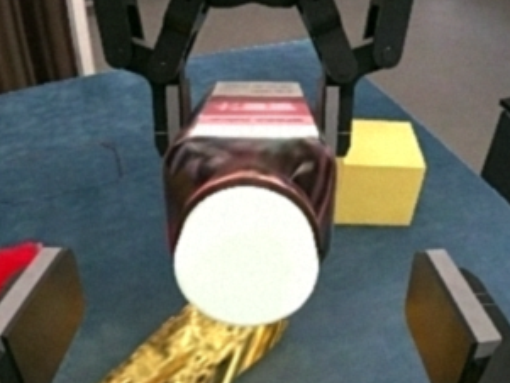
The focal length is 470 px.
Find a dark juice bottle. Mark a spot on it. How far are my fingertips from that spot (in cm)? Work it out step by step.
Where the fingertips would meet: pixel (242, 272), depth ≈ 11.7 cm
Dark juice bottle: pixel (204, 155), depth ≈ 13.7 cm
Forward = object depth − fingertip depth = 13.7 − 11.7 = 2.0 cm
Right of the fingertips ≈ -1.2 cm
Down from the fingertips ≈ -3.0 cm
Straight-line distance = √(forward² + right² + down²) = √(2.0² + (-1.2)² + (-3.0)²) = 3.8 cm
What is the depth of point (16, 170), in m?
0.466
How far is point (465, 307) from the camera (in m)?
0.083
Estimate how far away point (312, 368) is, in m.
0.296
